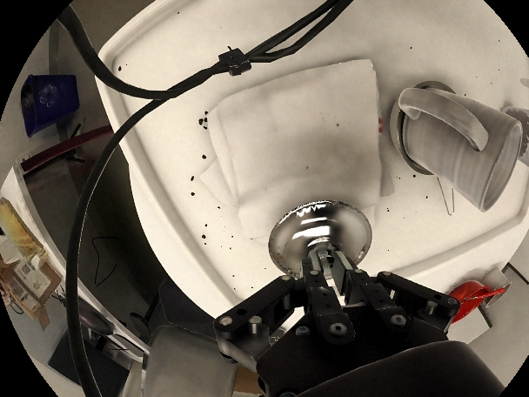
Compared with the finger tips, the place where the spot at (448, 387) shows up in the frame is lower.
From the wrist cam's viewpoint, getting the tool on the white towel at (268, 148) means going up.
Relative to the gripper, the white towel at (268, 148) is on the left.
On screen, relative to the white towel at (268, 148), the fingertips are lower.
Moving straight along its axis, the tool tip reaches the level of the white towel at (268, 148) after 1.2 inches.
